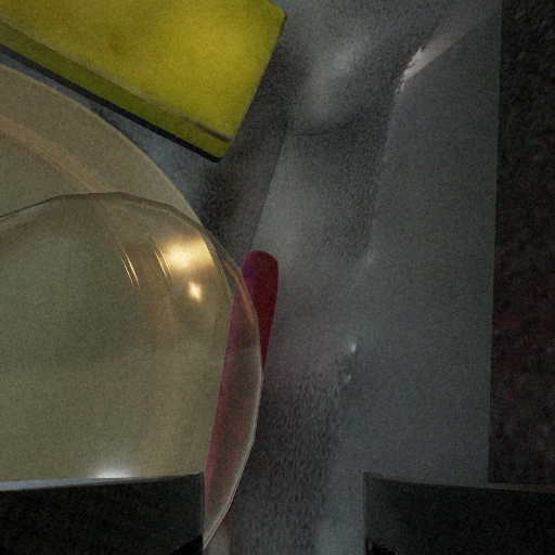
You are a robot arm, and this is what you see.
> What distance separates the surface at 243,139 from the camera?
187 millimeters
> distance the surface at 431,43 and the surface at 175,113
118 millimeters
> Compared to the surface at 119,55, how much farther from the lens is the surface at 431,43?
22 millimeters
